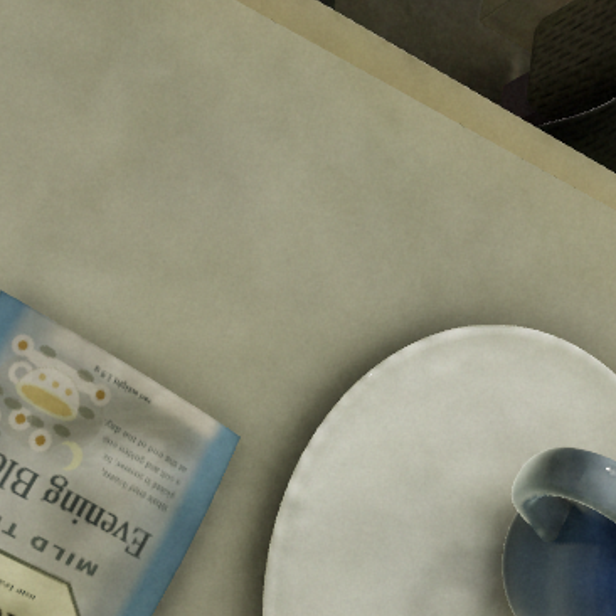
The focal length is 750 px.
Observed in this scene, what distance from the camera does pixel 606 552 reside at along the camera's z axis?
167mm

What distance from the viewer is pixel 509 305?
231 mm

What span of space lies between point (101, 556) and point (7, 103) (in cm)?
10.3

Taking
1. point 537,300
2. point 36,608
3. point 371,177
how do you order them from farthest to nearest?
point 537,300
point 371,177
point 36,608

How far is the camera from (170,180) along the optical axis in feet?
0.610

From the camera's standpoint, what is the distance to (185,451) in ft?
0.575

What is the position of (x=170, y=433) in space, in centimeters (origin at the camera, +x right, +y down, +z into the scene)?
(-3.2, 2.9, 17.4)

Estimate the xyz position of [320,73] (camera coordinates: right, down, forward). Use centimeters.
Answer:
(0.3, -6.4, 21.0)

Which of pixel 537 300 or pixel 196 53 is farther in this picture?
pixel 537 300

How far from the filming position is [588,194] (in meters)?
0.252

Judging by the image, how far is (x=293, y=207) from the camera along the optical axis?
0.659ft

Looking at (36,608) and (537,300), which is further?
(537,300)

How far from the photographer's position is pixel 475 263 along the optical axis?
0.745 ft

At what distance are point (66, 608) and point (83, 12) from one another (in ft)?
0.448

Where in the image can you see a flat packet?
[56,519]

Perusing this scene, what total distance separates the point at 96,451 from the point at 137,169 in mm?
68

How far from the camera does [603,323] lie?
0.248m

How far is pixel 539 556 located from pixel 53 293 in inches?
5.30
